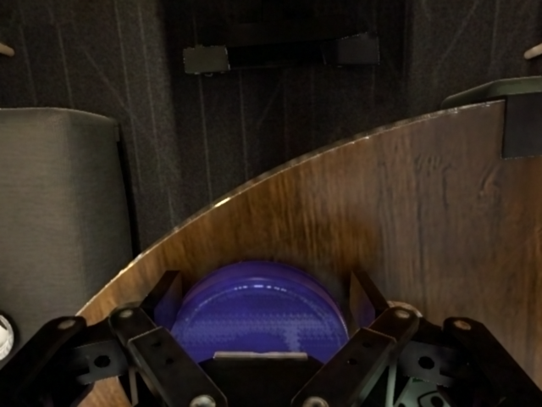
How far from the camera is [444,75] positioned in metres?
1.145

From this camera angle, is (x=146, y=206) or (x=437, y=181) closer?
(x=437, y=181)

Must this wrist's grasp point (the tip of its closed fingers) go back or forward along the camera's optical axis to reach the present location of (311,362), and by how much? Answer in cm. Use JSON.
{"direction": "back", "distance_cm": 7.9}

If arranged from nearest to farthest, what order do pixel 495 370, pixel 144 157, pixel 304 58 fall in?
pixel 495 370, pixel 304 58, pixel 144 157

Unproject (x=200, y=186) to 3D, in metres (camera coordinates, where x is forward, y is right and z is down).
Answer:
(1.239, -0.277, -0.065)

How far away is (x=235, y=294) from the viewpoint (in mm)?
148

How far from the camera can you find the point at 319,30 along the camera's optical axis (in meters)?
1.016

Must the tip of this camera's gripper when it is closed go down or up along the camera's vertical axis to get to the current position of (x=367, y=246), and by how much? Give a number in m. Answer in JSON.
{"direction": "up", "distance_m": 0.019}

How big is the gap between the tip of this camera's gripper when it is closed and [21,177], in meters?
0.895

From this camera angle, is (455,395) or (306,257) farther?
(306,257)

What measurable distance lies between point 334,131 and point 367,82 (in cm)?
20.5

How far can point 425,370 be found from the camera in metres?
0.110

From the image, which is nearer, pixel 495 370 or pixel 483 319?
pixel 495 370

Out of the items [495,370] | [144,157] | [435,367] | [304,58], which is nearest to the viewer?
[495,370]

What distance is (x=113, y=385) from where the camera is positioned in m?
0.178

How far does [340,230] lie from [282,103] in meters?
1.081

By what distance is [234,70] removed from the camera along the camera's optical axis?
1144 mm

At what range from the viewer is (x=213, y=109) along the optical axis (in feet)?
3.853

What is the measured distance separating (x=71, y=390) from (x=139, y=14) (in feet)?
4.238

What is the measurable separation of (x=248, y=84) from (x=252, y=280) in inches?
43.88

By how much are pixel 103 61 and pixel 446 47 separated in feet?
4.034

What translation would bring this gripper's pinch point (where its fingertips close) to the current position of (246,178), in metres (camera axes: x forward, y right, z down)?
(1.056, -0.091, -0.138)

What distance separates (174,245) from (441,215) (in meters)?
0.133

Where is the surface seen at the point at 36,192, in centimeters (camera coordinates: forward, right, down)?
(80.9, -60.0, -2.7)

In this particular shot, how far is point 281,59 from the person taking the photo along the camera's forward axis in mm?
1135

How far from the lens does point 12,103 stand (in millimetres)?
1172

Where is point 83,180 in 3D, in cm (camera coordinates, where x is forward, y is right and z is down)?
(88.9, -52.8, -6.6)
